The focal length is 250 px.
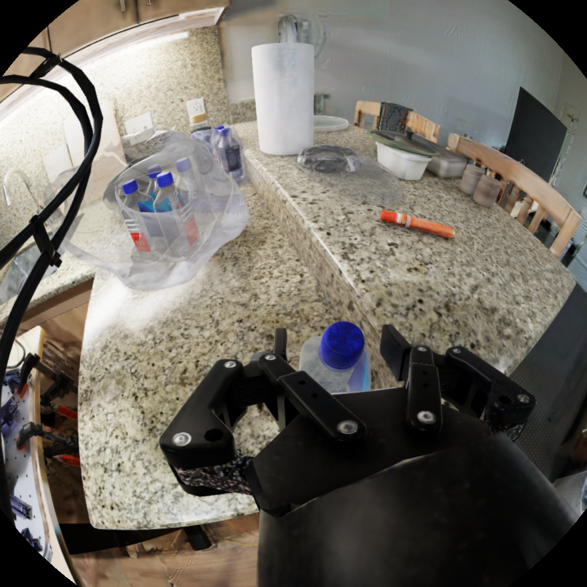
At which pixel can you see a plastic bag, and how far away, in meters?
[101,240], 0.450 meters

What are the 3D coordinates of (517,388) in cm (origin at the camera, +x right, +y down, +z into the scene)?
(9.3, 4.0, 6.9)

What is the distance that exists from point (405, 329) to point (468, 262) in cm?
17.1

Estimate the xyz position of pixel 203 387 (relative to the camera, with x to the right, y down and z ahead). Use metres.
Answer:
(-0.035, 0.037, 0.089)

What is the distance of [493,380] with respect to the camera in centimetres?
7.9

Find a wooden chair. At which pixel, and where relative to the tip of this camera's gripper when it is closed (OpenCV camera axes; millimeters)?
(491, 156), offset (542, -424, 317)

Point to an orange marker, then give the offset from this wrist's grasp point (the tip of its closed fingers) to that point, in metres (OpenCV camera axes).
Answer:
(446,230), offset (0.204, -0.125, 0.156)

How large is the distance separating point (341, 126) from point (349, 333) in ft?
2.808

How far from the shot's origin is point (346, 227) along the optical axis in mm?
350

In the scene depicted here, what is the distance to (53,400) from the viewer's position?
79.2 cm

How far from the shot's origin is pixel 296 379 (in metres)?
0.089

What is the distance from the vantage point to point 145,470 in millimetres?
234

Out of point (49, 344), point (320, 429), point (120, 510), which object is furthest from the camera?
point (49, 344)

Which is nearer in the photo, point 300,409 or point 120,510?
point 300,409

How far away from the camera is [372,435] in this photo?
6.6cm

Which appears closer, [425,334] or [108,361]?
[425,334]

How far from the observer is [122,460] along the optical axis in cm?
23.8

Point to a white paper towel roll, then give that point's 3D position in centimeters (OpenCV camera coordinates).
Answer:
[293,132], at (0.1, -38.3, 51.2)

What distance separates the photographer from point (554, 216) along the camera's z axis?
1.174 feet

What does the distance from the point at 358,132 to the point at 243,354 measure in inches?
32.47

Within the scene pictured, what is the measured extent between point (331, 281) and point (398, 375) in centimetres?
25.3
